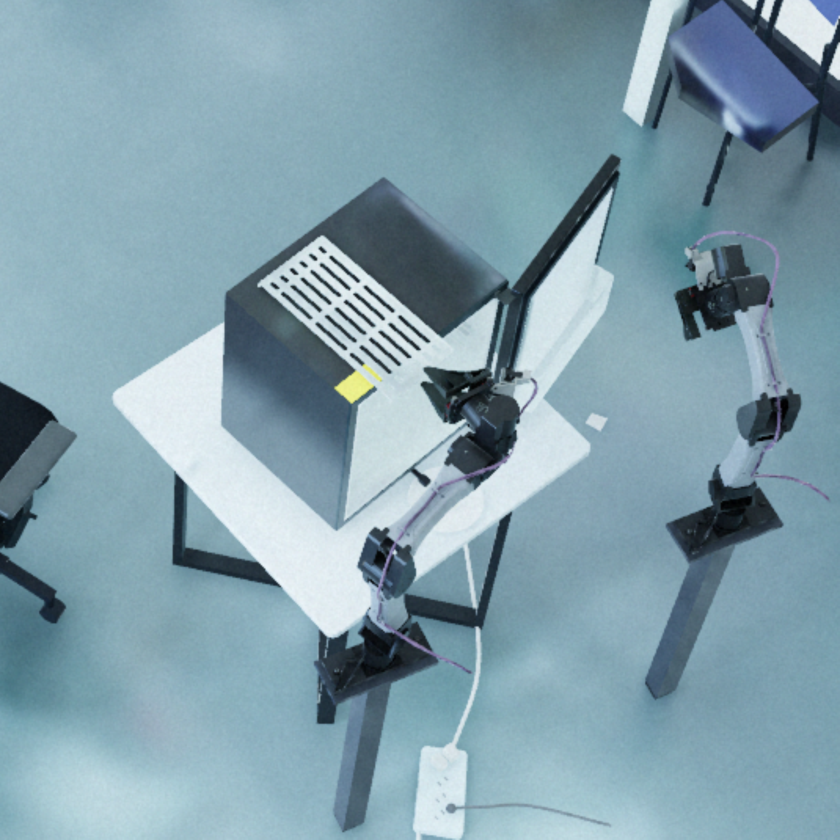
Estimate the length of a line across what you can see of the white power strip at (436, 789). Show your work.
Actual size ≈ 10.5 cm
Endpoints: (417, 787), (464, 792)
Size in pixels = sqrt((464 - 417)^2 + (792 - 787)^2) = 47 px
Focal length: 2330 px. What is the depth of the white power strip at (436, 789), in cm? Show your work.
Depth = focal length * actual size / size in pixels = 2330 * 10.5 / 47 = 520.5 cm
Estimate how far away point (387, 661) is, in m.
4.522
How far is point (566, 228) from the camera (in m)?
4.594
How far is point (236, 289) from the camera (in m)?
4.463
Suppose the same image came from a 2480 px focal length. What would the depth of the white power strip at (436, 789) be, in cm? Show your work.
Depth = focal length * actual size / size in pixels = 2480 * 10.5 / 47 = 554.0 cm
